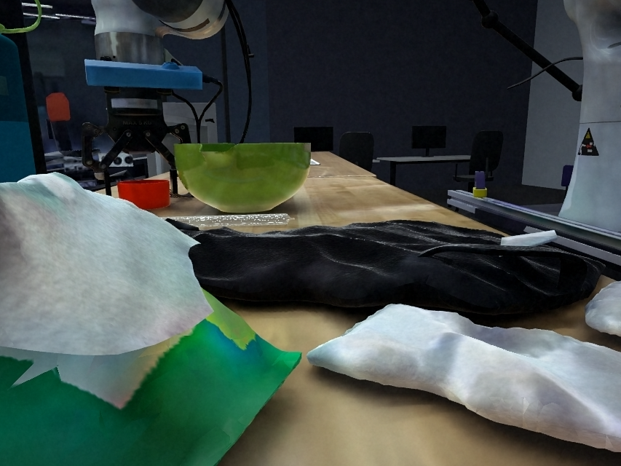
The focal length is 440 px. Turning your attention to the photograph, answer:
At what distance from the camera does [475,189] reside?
34.07 inches

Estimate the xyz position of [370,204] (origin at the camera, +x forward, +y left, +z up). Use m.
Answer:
(0.647, -0.088, 0.043)

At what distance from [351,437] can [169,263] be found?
8.1 centimetres

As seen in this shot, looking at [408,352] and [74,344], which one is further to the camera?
[408,352]

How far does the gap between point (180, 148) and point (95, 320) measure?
48.8cm

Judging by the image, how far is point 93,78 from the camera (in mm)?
509

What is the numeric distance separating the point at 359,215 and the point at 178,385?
45.1cm

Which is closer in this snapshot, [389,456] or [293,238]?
[389,456]

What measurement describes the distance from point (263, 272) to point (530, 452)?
15.3 cm

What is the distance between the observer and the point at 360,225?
0.40 m

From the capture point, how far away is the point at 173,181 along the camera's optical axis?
65.2 centimetres

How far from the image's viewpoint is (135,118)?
2.011ft

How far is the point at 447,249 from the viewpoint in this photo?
0.23 m

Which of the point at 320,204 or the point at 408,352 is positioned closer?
the point at 408,352

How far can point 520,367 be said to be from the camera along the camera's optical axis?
14.3 centimetres

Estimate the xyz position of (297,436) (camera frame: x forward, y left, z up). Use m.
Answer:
(0.145, 0.004, -0.067)

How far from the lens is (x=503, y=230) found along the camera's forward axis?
0.75 meters
